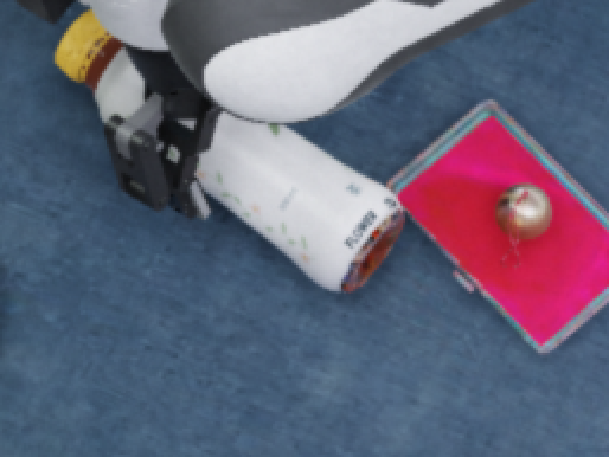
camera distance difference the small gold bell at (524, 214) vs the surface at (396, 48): 0.33 m
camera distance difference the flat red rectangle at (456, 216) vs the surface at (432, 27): 0.36 m
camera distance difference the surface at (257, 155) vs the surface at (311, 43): 0.31 m
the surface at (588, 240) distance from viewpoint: 1.84 m
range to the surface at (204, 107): 1.73 m
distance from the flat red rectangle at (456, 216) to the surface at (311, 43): 0.37 m
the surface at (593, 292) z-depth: 1.83 m
